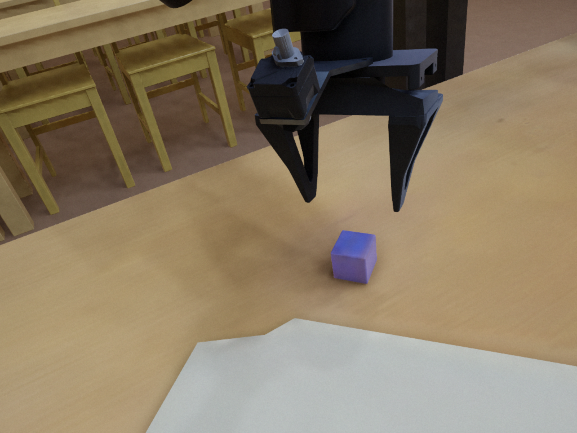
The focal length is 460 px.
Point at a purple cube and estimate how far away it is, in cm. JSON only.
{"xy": [347, 250], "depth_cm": 35.4}
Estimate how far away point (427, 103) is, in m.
0.260
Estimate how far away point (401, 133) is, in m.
0.266
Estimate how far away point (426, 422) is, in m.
0.259
